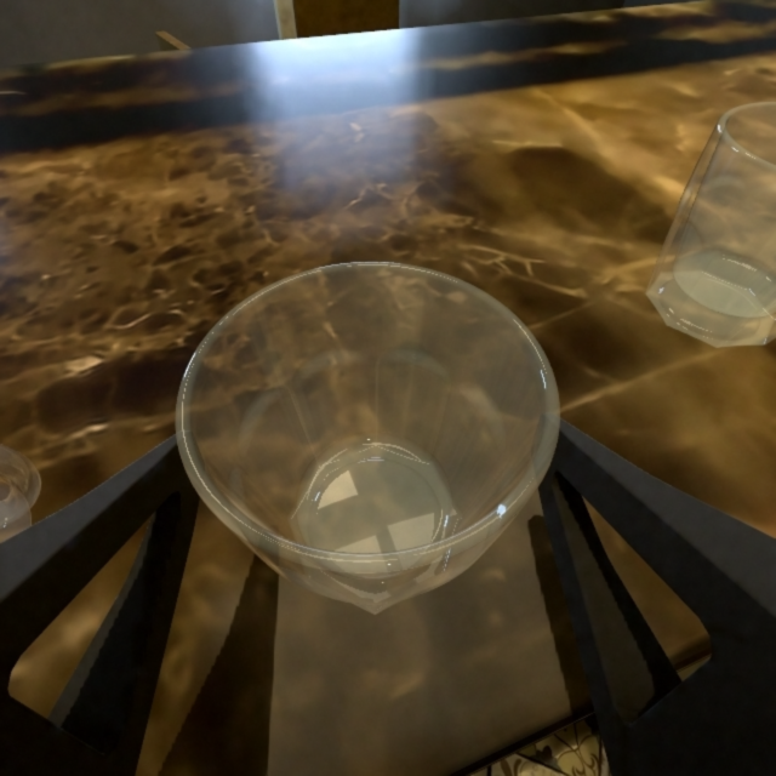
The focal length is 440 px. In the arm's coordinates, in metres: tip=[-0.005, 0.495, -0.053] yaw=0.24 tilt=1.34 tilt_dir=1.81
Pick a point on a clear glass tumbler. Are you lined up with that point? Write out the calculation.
Clear glass tumbler: at (324, 411)
Spot straight below the gripper: (371, 501)
Offset right in the picture ~ -0.015 m
Offset up in the picture ~ 0.024 m
Picture right, in the arm's axes = (cos(yaw), sin(yaw)) = (cos(0.24), sin(0.24)) = (0.971, 0.238)
Picture up, in the arm's axes = (-sin(yaw), cos(yaw)) = (-0.238, 0.971)
Move = offset right * picture right + offset up * picture up = -0.015 * (0.971, 0.238) + 0.024 * (-0.238, 0.971) = (-0.020, 0.020) m
Target = tip + move = (-0.005, 0.495) + (-0.020, 0.020) = (-0.025, 0.515) m
Length of the move = sqrt((-0.020)**2 + 0.020**2) = 0.028 m
Lined up (within 0.02 m)? 0.028 >= 0.02, so no
